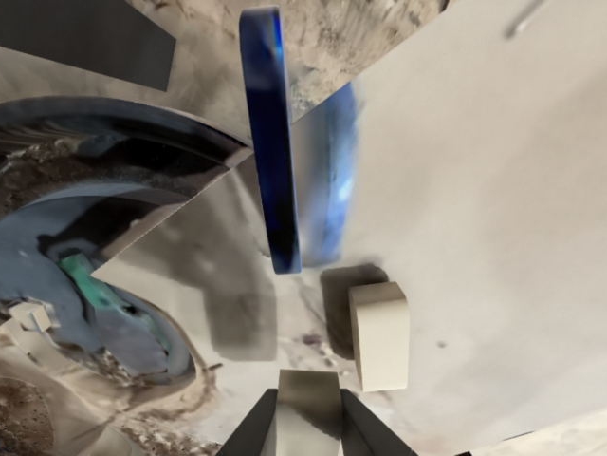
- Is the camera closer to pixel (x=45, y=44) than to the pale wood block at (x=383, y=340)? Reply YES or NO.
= NO
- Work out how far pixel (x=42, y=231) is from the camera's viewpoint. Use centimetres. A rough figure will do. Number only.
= 12
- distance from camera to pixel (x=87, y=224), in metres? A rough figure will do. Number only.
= 0.12
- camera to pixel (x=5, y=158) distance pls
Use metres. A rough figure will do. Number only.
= 0.12
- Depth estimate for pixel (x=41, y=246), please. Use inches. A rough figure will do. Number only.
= 5
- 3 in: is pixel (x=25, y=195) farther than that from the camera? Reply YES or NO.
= YES
